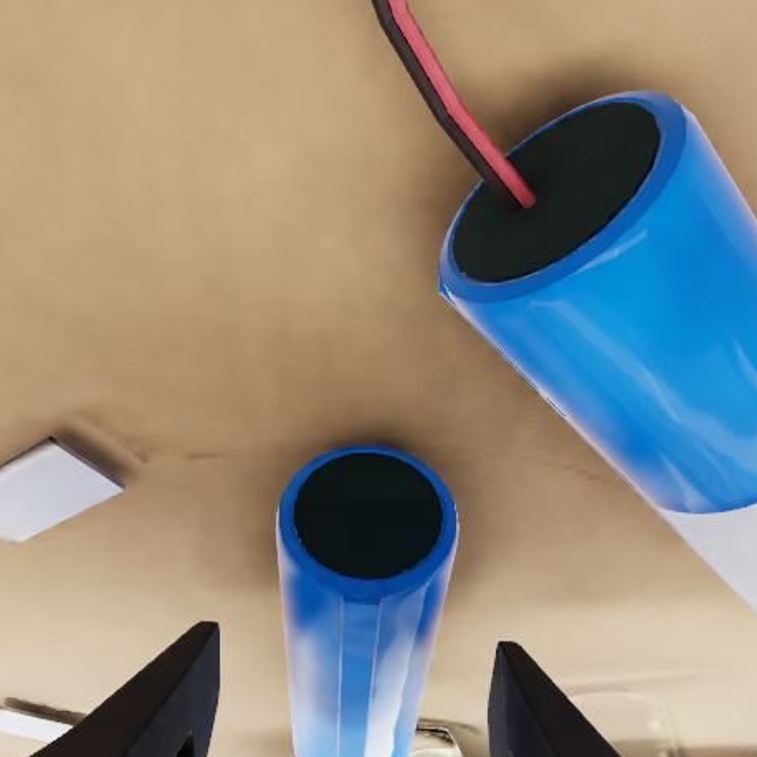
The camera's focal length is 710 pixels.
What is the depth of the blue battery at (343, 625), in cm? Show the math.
Physical size ~ 2.0 cm
Endpoints: (284, 625), (439, 625)
Size in the image = 439 - 284 = 155 px
Distance from the camera = focal length * physical size / size in the image = 710 * 2.0 / 155 = 9.2 cm
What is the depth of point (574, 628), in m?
0.124
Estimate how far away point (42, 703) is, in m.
0.161
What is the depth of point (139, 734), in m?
0.072
